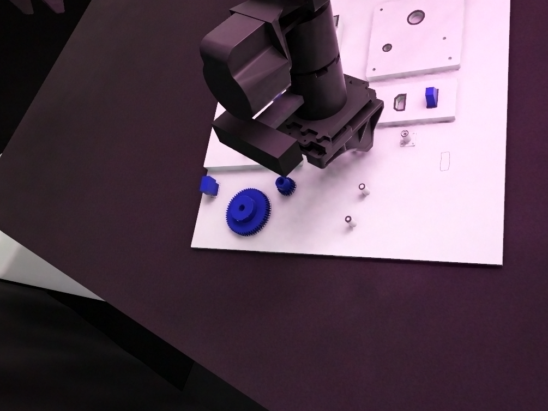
**Question:** Point (214, 270) is how far from the small blue cylindrical component near (285, 183)?
**Answer:** about 15.2 cm

**Question:** How far is point (497, 167) to point (72, 158)?
**Answer:** about 70.3 cm

**Question:** closer to camera: the small blue cylindrical component near (285, 183) or point (299, 59)?
**Answer:** point (299, 59)

**Question:** Is point (214, 270) nearer to the camera than point (72, 158), or the other way round?
**Answer:** point (214, 270)

**Question:** distance from camera to point (497, 167)?
**Answer:** about 48.7 cm

**Question:** How far into the scene is point (114, 319), counting from the camera?
**Answer:** about 168.2 cm

**Question:** Quick one: depth of point (439, 229)?
**Answer:** about 49.5 cm

**Question:** Point (92, 109) is how far from the camera?
**Answer:** about 87.9 cm

